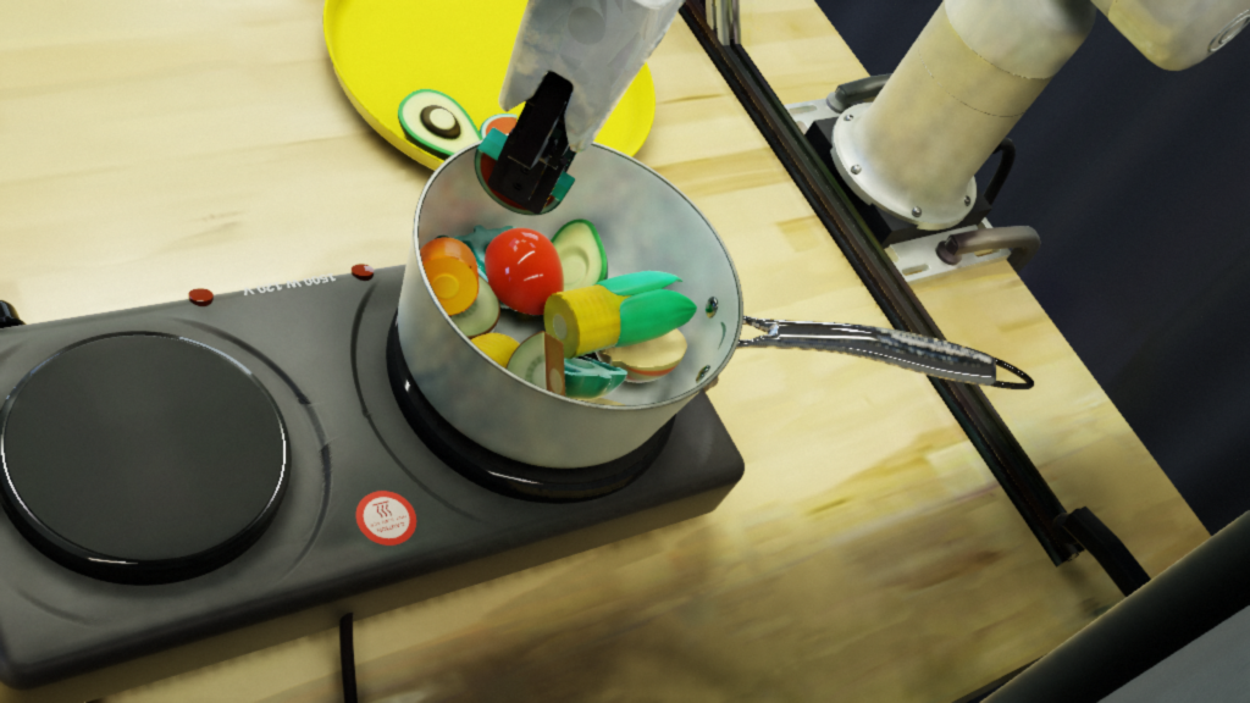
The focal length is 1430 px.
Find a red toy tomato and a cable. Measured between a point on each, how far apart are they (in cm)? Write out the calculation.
Red toy tomato: pixel (512, 256), depth ≈ 79.5 cm
Cable: pixel (349, 686), depth ≈ 73.3 cm
Offset in the image plane ≈ 23.7 cm
Depth offset = 79.5 - 73.3 = 6.2 cm
Total distance = √(offset in the image plane² + depth offset²) = √(23.7² + 6.2²) = 24.5 cm
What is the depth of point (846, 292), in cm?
106.3
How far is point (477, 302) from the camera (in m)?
0.791
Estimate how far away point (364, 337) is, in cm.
80.1
